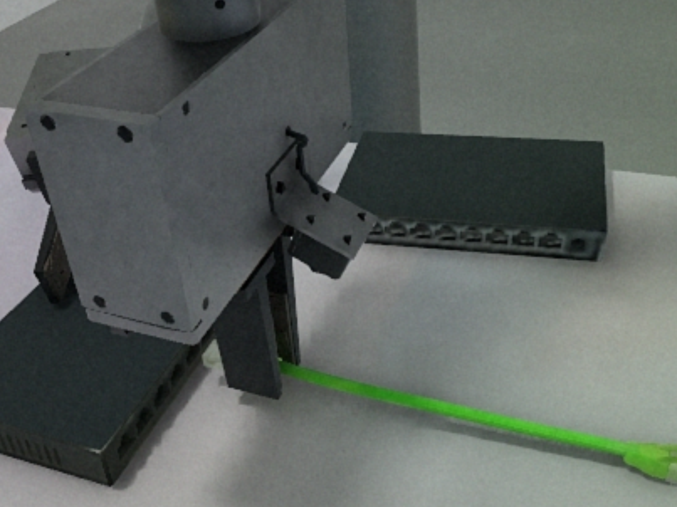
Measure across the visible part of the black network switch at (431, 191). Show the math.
True span ≈ 15.6 cm
Edge pixels: (337, 186), (606, 202)
Span in the image = √((606 - 337)² + (202 - 186)²) = 269 px
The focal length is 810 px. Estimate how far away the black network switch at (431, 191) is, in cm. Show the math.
Distance = focal length × true span / span in the image = 810 × 15.6 / 269 = 47.0 cm
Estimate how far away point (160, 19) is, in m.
0.28
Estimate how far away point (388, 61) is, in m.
0.83
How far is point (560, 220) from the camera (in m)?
0.45
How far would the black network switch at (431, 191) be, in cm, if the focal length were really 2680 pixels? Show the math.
Distance = focal length × true span / span in the image = 2680 × 15.6 / 269 = 155.4 cm
